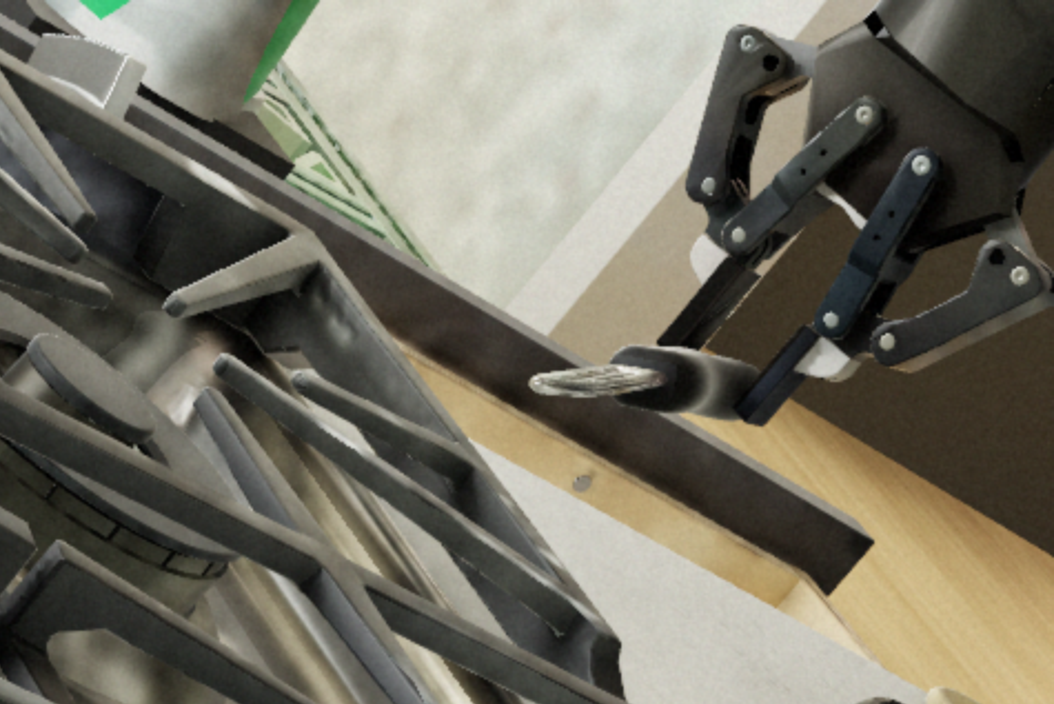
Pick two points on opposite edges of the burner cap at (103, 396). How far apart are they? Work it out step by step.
Real size ≈ 3.9 cm
Endpoints: (31, 339), (151, 435)
Size in the image = √((151 − 31)² + (435 − 339)²) = 154 px
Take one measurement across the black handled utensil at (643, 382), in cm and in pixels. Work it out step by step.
Real size ≈ 1.9 cm
Endpoints: (640, 408), (648, 346)
Size in the image = √((648 − 640)² + (408 − 346)²) = 63 px
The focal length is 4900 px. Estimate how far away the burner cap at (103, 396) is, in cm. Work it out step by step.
Depth = focal length × real size / size in the image = 4900 × 3.9 / 154 = 124.1 cm
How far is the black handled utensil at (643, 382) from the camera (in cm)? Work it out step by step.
Depth = focal length × real size / size in the image = 4900 × 1.9 / 63 = 147.8 cm
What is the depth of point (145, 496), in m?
1.128
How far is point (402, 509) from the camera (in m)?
1.282
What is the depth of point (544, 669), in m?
1.221
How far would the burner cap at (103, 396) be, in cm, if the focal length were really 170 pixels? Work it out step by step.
Depth = focal length × real size / size in the image = 170 × 3.9 / 154 = 4.3 cm
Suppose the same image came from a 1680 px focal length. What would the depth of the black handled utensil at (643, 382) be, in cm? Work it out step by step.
Depth = focal length × real size / size in the image = 1680 × 1.9 / 63 = 50.7 cm
